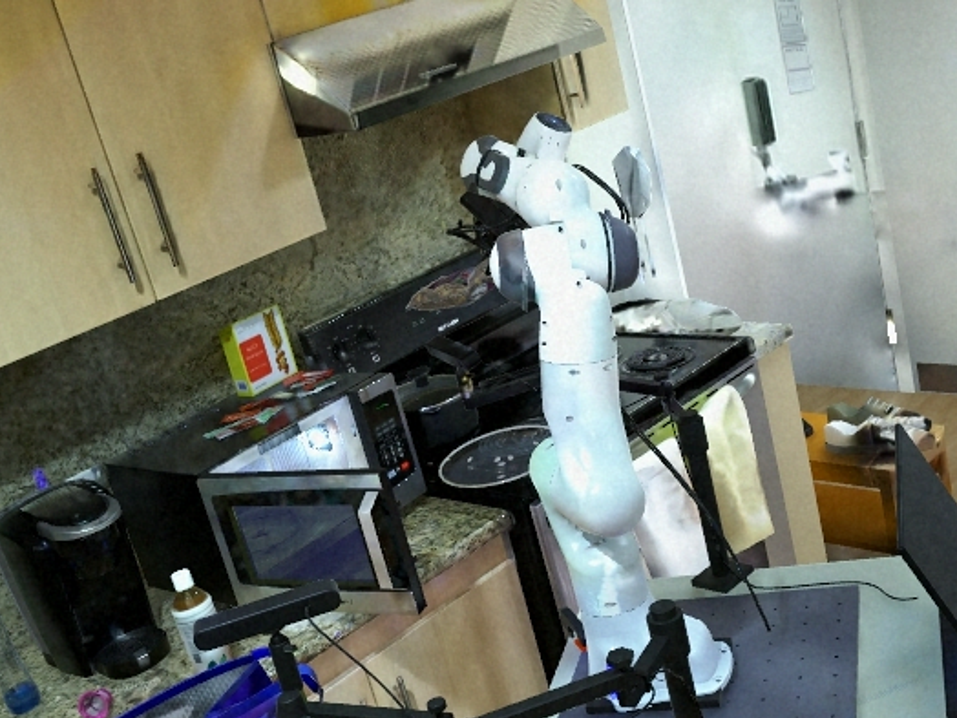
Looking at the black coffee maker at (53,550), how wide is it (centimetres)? The black coffee maker at (53,550): about 20 centimeters.
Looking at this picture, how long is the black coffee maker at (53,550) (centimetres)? Somewhere around 30 centimeters.
